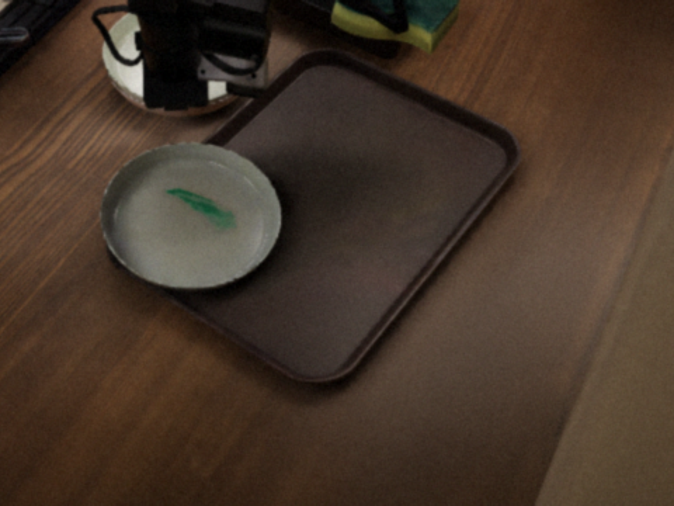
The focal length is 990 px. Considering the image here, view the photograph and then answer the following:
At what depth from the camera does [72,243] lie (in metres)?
1.01

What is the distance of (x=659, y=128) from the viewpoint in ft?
3.77

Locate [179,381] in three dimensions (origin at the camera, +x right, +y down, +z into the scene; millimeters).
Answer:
(-148, 120, 917)

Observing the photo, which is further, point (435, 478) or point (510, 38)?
point (510, 38)

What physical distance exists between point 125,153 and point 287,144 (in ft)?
0.59

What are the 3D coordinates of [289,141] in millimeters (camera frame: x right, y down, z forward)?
(-53, -126, 1112)

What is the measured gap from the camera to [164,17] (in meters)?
0.91

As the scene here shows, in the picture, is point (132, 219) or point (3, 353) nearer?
point (3, 353)

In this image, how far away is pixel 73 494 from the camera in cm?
84.3

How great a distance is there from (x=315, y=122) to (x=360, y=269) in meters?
0.21

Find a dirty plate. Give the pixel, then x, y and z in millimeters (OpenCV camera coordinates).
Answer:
(152, 218), at (-191, -36, 1014)

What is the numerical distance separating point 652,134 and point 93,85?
0.65 meters

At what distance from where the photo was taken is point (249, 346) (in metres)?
0.93

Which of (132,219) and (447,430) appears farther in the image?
(132,219)

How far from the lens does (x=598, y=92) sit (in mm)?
1185

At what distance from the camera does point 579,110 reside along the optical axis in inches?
45.85

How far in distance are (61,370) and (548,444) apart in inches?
17.87

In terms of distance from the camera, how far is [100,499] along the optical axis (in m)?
0.84
